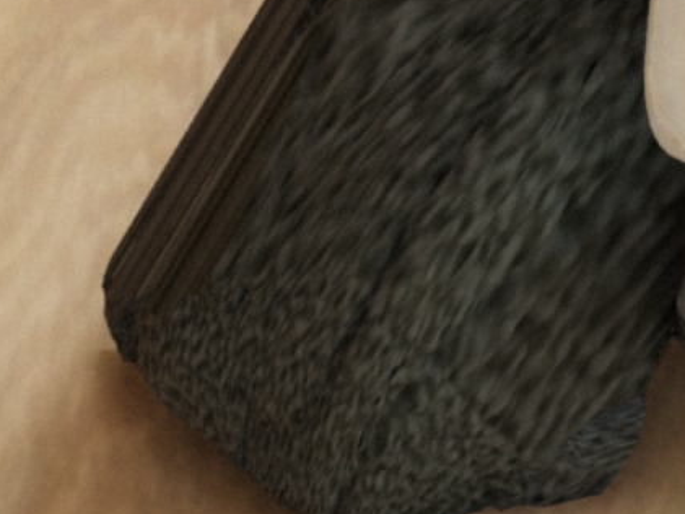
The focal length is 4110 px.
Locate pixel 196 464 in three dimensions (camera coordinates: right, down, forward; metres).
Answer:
(-0.019, 0.027, 0.534)

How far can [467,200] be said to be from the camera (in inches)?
19.38

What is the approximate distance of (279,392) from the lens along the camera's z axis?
50.6 cm

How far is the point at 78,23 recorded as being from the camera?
23.73 inches

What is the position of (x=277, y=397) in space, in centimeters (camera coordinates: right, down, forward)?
(-0.8, 1.7, 50.7)

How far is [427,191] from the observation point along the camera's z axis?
1.621ft

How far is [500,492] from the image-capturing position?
1.728ft

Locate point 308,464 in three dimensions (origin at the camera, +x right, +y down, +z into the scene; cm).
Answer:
(-0.4, 2.6, 50.9)

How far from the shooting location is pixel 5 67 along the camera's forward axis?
59.5cm

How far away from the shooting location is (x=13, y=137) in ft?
1.913

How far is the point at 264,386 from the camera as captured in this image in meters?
0.507

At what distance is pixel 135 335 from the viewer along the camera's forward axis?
0.529 meters
